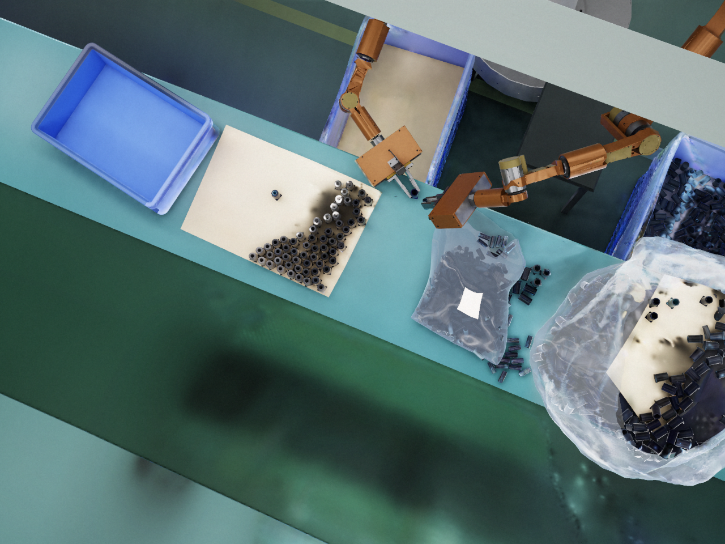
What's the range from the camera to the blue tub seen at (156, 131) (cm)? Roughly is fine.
Around 231 centimetres
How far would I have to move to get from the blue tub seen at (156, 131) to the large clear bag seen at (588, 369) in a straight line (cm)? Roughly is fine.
Around 129 centimetres
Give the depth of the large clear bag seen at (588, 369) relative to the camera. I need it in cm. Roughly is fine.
Around 205 centimetres
